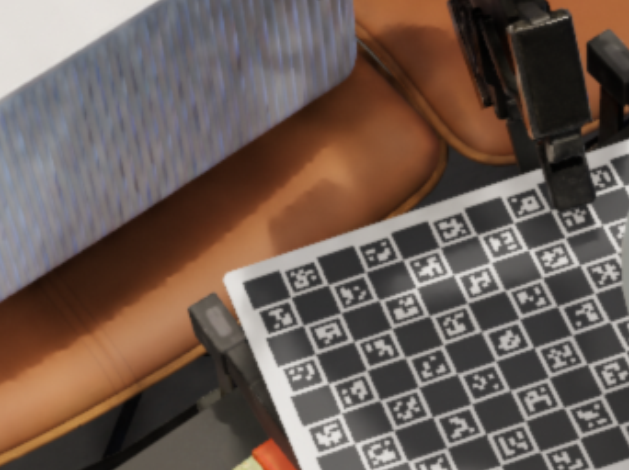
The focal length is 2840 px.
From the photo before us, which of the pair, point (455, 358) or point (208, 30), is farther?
point (208, 30)

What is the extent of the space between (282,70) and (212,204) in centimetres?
9.2

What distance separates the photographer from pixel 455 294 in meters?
1.41

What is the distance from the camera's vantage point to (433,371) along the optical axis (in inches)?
54.23

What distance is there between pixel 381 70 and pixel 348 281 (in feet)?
0.74

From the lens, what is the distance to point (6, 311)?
5.166 feet

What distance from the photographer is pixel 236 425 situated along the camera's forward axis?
4.705 feet

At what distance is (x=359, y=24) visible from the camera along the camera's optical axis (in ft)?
5.35

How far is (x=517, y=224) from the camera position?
143.2cm

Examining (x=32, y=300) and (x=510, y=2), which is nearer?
(x=510, y=2)

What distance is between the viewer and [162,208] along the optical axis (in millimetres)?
1604

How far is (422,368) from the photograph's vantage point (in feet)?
4.53

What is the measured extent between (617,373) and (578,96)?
0.14 meters

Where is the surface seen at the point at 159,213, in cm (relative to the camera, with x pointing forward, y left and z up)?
(160.3, 8.8, 1.2)

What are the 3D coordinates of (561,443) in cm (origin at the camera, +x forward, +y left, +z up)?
(134.0, -11.7, -9.9)

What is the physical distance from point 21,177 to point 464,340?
0.26 metres

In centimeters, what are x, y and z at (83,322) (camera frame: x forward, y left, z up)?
(156.5, 12.7, -4.8)

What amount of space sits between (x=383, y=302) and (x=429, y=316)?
0.084ft

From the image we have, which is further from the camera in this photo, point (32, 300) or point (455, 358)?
point (32, 300)

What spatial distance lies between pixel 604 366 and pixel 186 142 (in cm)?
29.6

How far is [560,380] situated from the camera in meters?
1.36
